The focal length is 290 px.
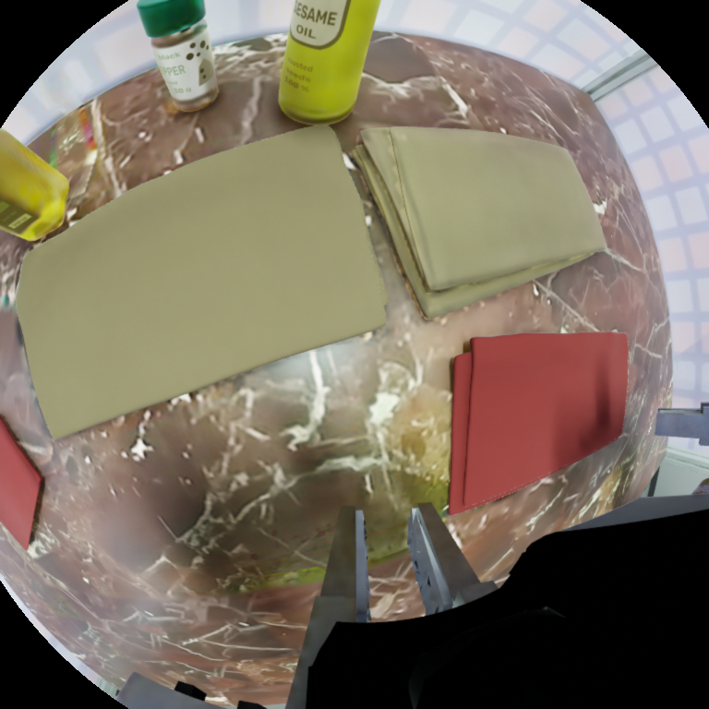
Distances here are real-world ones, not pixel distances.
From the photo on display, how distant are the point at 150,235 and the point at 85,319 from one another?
0.216 feet

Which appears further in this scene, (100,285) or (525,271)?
(525,271)

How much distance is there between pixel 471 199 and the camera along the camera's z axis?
0.163 m

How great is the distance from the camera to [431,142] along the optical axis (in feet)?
0.515

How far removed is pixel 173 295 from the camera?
0.439ft

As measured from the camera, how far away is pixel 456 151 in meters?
0.162

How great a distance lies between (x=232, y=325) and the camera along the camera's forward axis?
0.141 metres

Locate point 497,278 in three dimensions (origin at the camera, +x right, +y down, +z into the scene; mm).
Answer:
(97, -52, 175)

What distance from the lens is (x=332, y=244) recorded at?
0.150m

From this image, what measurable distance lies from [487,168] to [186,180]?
20.4 centimetres

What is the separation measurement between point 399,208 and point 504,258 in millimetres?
78

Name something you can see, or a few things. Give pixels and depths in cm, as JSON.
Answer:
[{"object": "small spice jar", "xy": [189, 77], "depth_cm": 9.7}, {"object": "olive green folded napkin", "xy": [270, 255], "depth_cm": 14.4}, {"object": "red folded napkin", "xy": [535, 402], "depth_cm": 19.0}]

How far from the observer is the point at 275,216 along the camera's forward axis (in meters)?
0.145

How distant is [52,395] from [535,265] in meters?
0.351

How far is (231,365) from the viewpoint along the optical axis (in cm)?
14.3

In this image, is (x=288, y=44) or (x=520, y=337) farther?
(x=520, y=337)

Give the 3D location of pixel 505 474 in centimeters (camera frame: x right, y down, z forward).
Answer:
(11.5, 9.1, 18.7)
